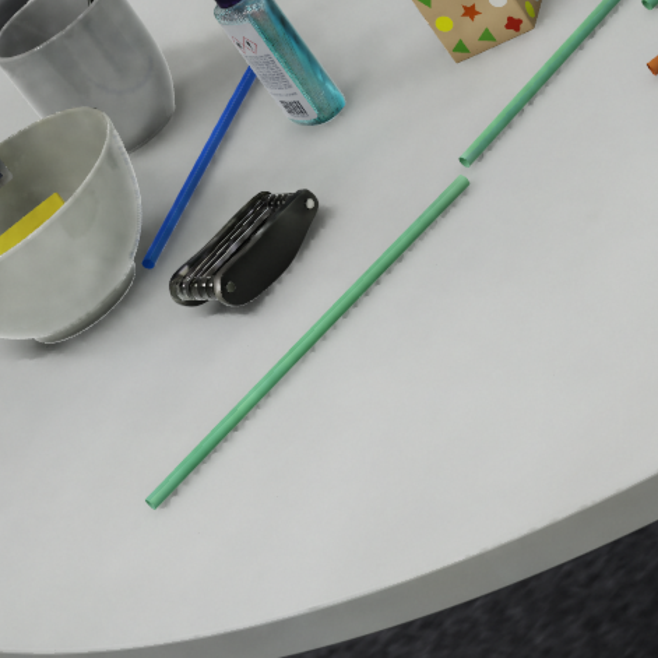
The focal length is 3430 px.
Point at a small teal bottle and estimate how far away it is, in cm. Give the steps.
Pixel: (296, 95)
Edge pixels: (239, 1), (326, 122)
Span in the image = sqrt((326 - 239)**2 + (122 - 1)**2) = 149 px
Real span ~ 9.0 cm
Depth = focal length * real span / span in the image = 3430 * 9.0 / 149 = 207.2 cm
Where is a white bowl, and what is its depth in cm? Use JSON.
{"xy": [71, 298], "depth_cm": 194.6}
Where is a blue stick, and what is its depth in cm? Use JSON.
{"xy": [214, 144], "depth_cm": 207.6}
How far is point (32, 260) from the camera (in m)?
1.92
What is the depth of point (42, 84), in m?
2.12
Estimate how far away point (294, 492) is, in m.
1.68
